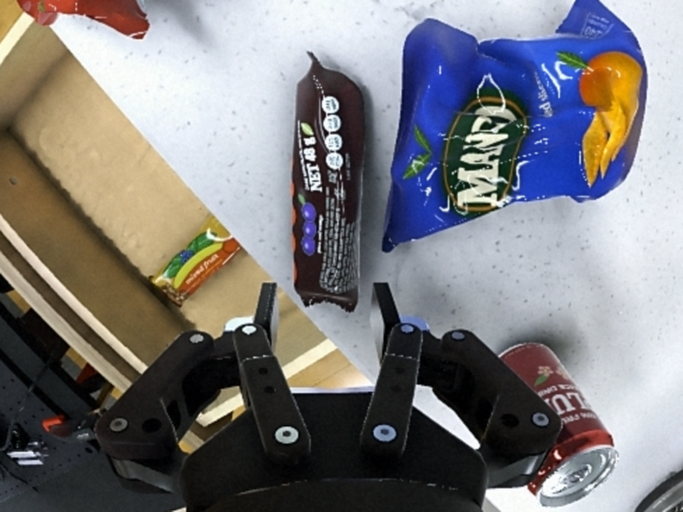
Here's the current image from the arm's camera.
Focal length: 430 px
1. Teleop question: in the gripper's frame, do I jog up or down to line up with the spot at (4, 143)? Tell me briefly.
It's up.
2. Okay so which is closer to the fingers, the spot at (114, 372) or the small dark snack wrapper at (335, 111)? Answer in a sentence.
Measured against the spot at (114, 372) and the small dark snack wrapper, the gripper tips sit closer to the small dark snack wrapper.
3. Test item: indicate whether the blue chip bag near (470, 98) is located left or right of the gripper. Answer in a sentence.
The blue chip bag near (470, 98) lies to the gripper's right.
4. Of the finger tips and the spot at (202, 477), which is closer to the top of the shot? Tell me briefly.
The finger tips are closer to the top edge than the spot at (202, 477).
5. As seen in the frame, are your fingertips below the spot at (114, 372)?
No.
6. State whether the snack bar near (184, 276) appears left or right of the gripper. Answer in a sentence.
Horizontally, the snack bar near (184, 276) is offset from the gripper to the left.
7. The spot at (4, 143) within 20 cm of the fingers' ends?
No
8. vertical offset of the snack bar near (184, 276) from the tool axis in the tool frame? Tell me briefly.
It's 7.6 cm down in the gripper's frame.
